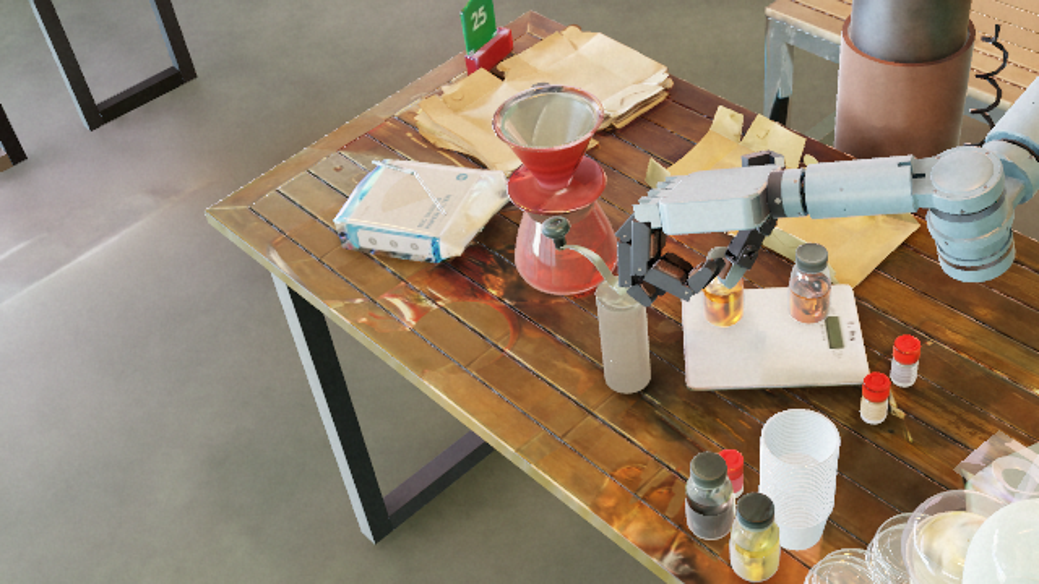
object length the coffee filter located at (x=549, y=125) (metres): 0.1
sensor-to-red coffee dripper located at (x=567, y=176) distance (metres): 1.3
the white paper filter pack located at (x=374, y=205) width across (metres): 0.2
